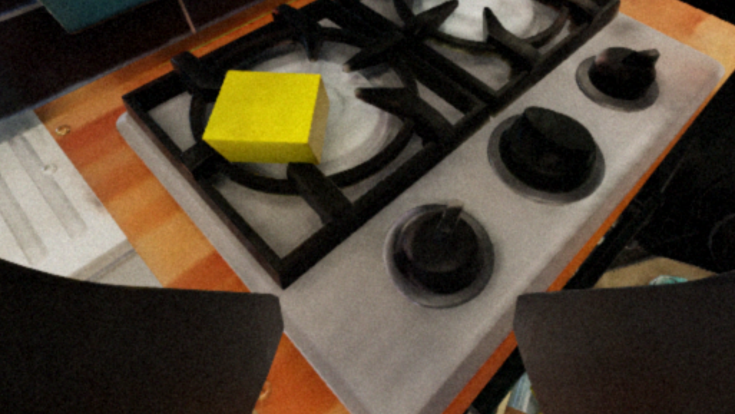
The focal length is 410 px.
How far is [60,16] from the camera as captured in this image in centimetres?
20.6

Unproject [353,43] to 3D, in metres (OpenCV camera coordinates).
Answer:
(-0.008, -0.096, 0.241)

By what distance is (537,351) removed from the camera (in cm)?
8.9

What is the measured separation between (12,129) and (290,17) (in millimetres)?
167

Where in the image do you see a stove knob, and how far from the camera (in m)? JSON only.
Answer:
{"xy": [440, 245], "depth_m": 0.166}

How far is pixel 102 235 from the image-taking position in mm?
210

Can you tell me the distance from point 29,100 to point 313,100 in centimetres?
19.0

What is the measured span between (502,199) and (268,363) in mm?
134

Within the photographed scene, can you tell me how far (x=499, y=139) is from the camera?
0.209 m

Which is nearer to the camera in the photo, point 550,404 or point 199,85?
point 550,404

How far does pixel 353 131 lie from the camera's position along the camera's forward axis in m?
0.210

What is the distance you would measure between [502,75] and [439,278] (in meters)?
0.143

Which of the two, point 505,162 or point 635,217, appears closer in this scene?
point 505,162

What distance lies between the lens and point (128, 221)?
214 millimetres

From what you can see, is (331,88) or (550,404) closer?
(550,404)

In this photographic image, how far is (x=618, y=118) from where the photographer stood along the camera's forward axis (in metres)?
0.220

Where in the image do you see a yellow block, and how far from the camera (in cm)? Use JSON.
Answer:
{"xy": [284, 129], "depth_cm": 16.3}

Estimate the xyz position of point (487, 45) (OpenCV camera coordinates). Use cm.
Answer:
(7.0, -9.4, 23.1)

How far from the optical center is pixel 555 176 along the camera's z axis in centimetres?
18.6
